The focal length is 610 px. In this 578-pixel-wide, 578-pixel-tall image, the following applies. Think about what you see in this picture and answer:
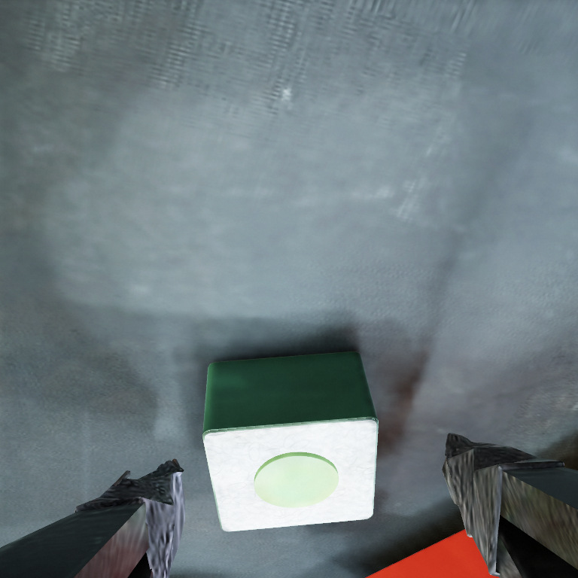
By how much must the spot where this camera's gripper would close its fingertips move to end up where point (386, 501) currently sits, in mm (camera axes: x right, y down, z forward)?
(24, 24, 42)

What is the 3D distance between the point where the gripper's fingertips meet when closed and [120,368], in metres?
0.051

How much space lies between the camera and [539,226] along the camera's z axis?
0.130 m

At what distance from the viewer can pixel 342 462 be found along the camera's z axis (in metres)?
0.136

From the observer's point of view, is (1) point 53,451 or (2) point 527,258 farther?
(1) point 53,451

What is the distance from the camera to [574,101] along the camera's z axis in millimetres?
114

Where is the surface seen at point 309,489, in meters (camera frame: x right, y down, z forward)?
(0.005, 0.046, 0.139)

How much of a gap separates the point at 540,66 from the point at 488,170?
0.021 meters

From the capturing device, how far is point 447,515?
191 mm

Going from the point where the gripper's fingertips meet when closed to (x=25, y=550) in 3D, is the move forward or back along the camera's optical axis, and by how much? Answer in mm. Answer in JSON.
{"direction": "back", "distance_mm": 51}

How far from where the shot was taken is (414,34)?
0.343ft

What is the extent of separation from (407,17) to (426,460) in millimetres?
120

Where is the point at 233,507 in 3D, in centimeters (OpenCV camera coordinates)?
(-1.3, 5.1, 14.3)

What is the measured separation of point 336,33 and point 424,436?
110mm

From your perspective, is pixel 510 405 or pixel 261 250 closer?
pixel 261 250

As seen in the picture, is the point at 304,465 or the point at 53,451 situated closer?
the point at 304,465

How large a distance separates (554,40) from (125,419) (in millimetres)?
127

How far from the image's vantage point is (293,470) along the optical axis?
0.443ft

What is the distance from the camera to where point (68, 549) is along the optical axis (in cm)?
9.1

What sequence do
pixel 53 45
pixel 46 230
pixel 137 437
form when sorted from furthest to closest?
pixel 137 437, pixel 46 230, pixel 53 45

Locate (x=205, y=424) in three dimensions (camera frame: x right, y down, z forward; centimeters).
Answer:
(-1.8, 2.9, 13.0)

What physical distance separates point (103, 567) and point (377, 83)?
9.2 cm

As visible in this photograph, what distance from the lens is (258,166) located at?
4.61 inches

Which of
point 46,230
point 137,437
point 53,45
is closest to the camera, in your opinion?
point 53,45

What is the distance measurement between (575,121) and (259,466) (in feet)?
0.315

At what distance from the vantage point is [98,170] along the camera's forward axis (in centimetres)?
11.5

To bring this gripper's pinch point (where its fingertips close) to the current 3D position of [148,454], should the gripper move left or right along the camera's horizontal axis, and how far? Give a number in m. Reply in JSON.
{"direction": "left", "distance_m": 0.043}
